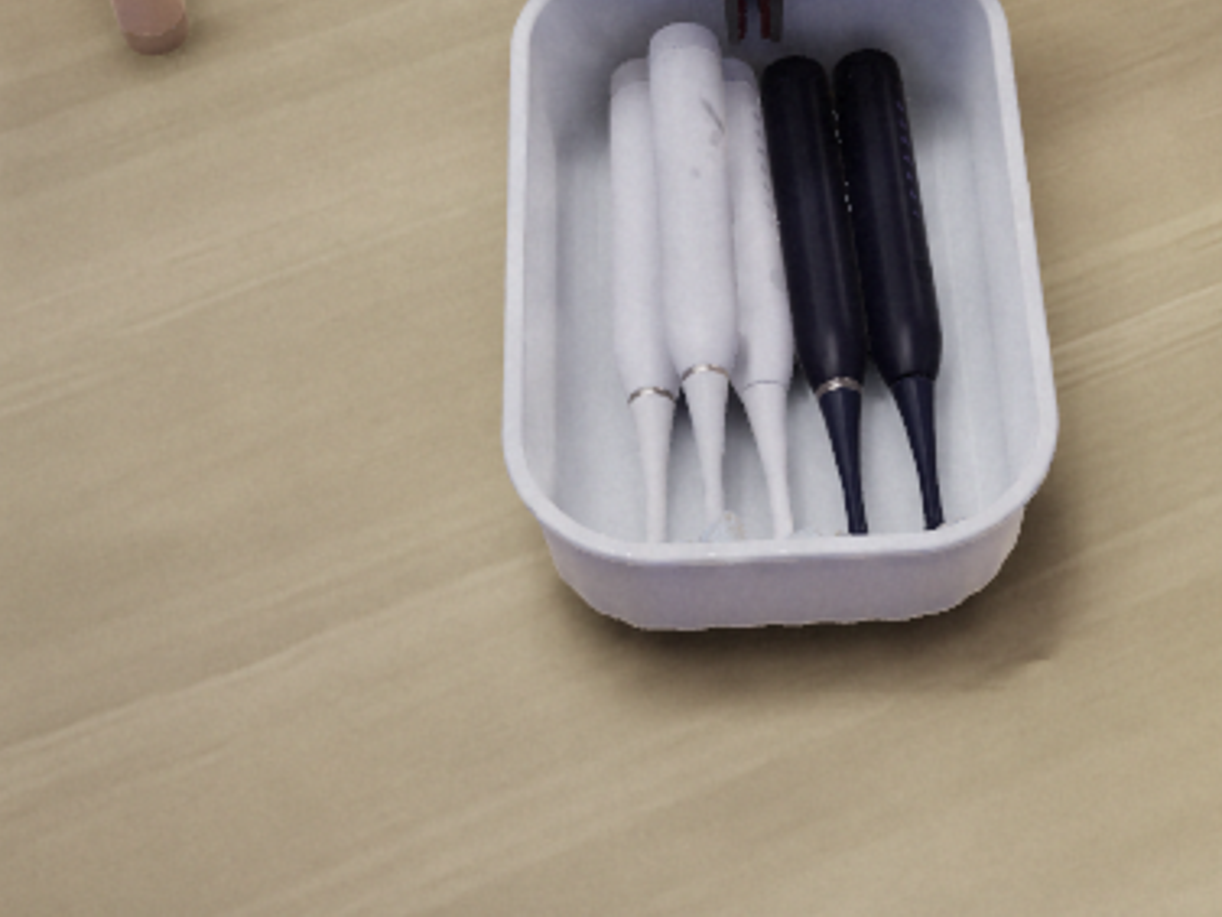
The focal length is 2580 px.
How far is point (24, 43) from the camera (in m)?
0.925
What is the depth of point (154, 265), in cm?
86.7
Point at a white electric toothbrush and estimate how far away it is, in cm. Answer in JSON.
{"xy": [674, 112], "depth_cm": 83.7}
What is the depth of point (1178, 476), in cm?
81.8
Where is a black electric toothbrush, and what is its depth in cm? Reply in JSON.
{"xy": [810, 242], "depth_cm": 83.2}
